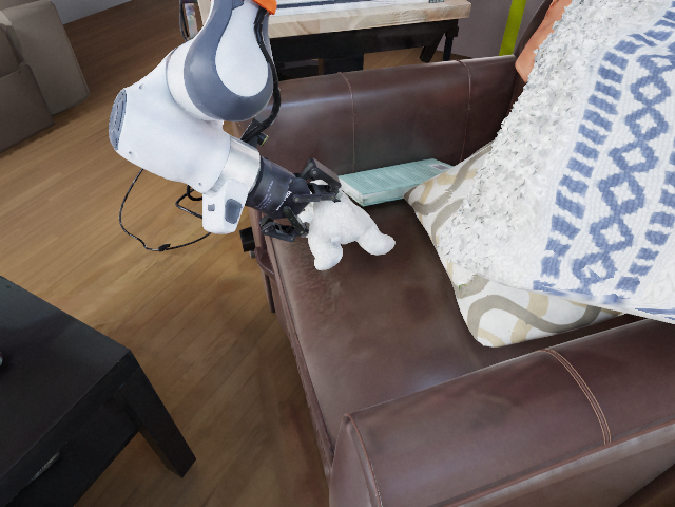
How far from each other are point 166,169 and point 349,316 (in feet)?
1.16

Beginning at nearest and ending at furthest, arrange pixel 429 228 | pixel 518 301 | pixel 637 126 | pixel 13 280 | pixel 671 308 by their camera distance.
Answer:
pixel 671 308, pixel 637 126, pixel 518 301, pixel 429 228, pixel 13 280

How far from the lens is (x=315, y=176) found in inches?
26.42

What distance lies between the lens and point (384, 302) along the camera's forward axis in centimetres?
75.2

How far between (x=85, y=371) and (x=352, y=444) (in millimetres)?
480

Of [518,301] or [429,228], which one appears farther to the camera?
[429,228]

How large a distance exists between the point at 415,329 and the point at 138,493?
0.74 meters

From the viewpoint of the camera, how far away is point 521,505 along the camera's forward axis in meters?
0.62

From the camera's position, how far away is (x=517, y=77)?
103.9 cm

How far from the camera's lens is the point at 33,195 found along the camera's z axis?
176.4 centimetres

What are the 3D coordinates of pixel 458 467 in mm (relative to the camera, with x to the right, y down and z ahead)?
(106, 187, 407)

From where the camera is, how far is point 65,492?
0.83 metres

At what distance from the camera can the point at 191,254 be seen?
5.014 feet

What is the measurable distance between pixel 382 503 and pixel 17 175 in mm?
2039

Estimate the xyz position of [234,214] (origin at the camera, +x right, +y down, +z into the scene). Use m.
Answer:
(-0.135, -0.051, 0.611)

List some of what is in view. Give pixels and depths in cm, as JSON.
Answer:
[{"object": "white teddy bear", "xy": [331, 218], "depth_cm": 71.6}, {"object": "yellow-green strip", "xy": [507, 44], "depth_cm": 224.6}]

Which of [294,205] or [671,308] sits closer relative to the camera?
[671,308]

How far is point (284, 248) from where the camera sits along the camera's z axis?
874mm
